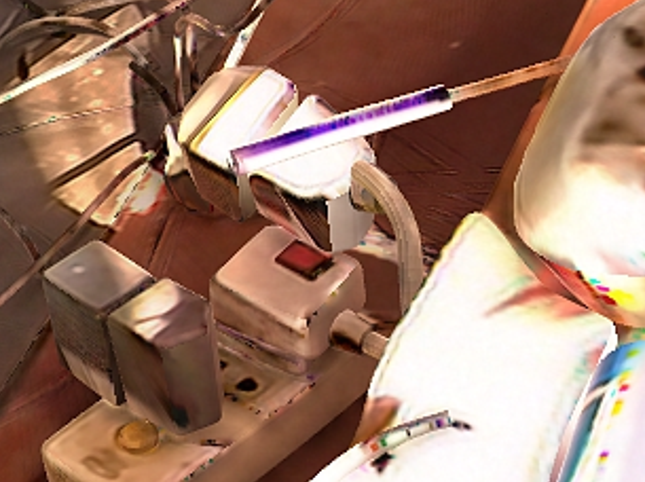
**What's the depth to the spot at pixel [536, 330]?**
0.624 meters

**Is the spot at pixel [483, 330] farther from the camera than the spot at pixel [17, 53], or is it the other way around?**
the spot at pixel [17, 53]

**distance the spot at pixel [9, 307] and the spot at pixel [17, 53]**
0.167 meters

